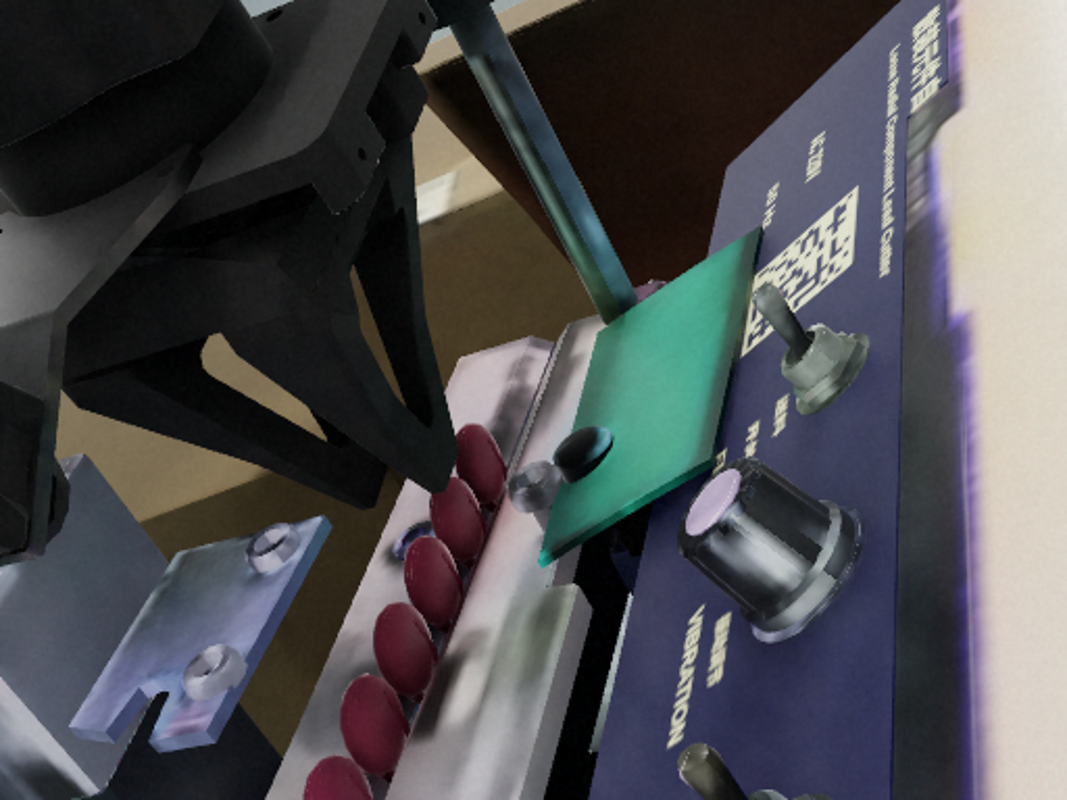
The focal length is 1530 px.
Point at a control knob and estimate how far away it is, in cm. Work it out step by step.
Pixel: (761, 517)
Endpoints: (700, 489), (828, 591)
Span in the image = √((828 − 700)² + (591 − 489)²) = 164 px
Real span ≈ 2.6 cm
Distance = focal length × real span / span in the image = 1530 × 2.6 / 164 = 24.3 cm
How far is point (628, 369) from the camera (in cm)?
35.9
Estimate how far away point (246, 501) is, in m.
1.126
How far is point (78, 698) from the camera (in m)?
0.277
